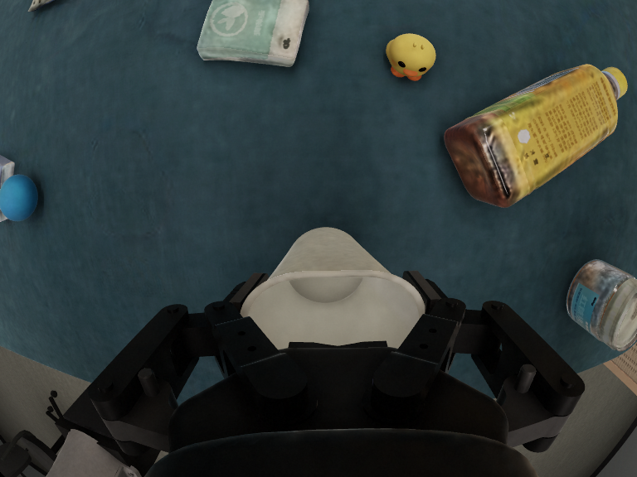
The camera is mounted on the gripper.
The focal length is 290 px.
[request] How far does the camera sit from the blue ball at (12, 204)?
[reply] about 0.177 meters
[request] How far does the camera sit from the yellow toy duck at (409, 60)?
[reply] about 0.164 meters
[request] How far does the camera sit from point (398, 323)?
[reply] about 0.135 meters
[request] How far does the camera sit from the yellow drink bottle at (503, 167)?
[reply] about 0.147 meters
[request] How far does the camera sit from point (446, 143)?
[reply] about 0.190 meters
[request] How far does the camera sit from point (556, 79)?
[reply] about 0.135 meters
